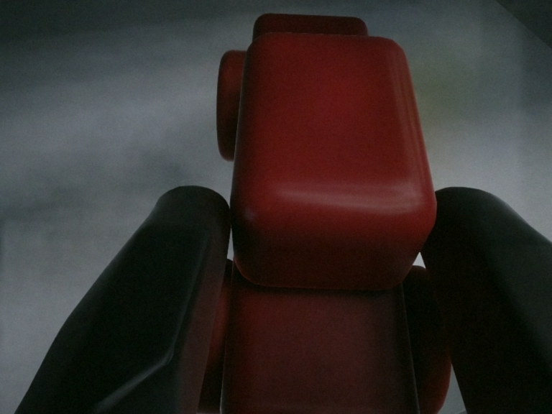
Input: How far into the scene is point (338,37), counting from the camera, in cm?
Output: Looks like 10cm.
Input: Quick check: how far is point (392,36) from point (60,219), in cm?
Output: Just about 28cm.
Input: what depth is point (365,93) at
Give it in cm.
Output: The camera is 9cm from point (365,93).
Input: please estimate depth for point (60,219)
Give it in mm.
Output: Looks like 247mm.
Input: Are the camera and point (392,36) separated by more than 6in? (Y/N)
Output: Y.
